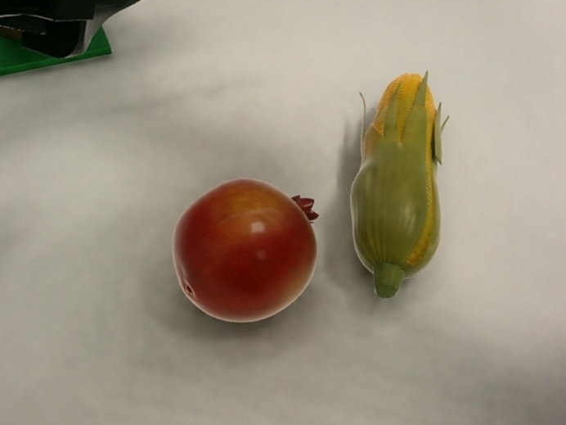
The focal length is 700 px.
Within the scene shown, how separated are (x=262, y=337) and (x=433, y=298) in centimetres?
10.3

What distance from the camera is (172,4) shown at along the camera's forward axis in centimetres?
63.2

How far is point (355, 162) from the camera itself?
487mm

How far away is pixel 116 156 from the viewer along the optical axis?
0.489 m

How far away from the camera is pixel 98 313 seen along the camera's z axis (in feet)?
1.301

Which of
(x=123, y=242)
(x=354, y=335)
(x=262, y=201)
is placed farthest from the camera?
(x=123, y=242)

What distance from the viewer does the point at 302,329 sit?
390 mm

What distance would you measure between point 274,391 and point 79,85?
306mm

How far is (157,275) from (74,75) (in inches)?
8.67

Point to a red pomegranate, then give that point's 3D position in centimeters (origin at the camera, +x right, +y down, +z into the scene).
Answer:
(235,278), at (-2.4, 3.3, 34.6)

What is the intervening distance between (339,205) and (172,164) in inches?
4.70

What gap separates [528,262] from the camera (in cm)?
42.5

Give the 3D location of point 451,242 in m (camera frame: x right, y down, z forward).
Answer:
(0.105, 0.019, 0.436)

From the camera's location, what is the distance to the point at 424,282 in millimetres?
413

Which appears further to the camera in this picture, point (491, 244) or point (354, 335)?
point (491, 244)

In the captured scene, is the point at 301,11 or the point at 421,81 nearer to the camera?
the point at 421,81

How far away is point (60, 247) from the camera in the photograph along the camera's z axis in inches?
16.94

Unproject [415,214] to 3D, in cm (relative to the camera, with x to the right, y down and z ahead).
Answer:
(7.3, 0.1, 38.7)
